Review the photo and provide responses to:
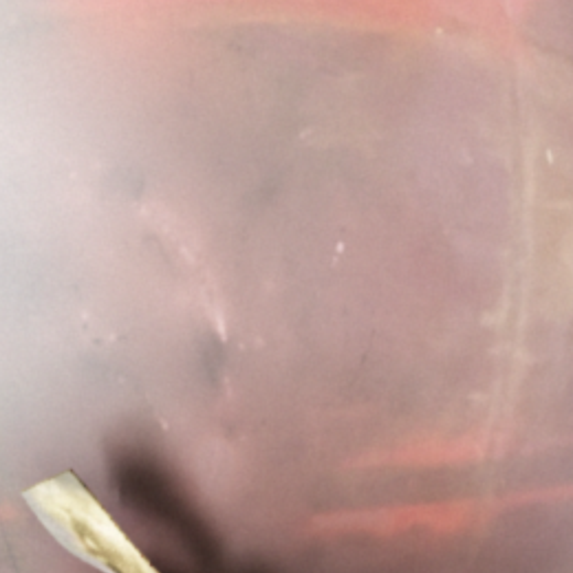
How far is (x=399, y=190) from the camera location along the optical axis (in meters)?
0.116

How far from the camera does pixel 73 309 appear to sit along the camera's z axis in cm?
10.5

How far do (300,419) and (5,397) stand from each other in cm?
7.3

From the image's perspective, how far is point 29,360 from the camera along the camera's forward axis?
10.4cm

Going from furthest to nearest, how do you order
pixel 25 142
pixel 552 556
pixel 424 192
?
pixel 552 556, pixel 424 192, pixel 25 142

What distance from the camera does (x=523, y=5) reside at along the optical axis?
0.379 ft

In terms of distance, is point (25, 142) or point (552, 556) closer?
point (25, 142)

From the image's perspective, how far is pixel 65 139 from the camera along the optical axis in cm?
9.9

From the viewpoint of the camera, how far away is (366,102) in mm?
111

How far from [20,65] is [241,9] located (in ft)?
0.158

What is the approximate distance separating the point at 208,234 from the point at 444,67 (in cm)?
7.1

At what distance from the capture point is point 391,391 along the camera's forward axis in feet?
0.407

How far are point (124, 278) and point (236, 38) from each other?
0.060m

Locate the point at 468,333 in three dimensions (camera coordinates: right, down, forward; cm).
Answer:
(4.7, 1.0, 12.6)

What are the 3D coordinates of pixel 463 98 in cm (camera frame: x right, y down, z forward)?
(4.4, -4.8, 11.6)

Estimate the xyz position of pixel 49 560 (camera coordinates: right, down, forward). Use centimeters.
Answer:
(-6.5, 7.4, 11.2)

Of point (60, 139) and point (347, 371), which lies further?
point (347, 371)

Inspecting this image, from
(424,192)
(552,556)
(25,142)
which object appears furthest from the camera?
(552,556)

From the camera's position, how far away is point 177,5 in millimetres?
100

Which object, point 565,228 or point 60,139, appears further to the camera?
point 565,228

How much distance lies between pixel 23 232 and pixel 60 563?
9.1 centimetres

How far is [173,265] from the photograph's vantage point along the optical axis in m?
0.108
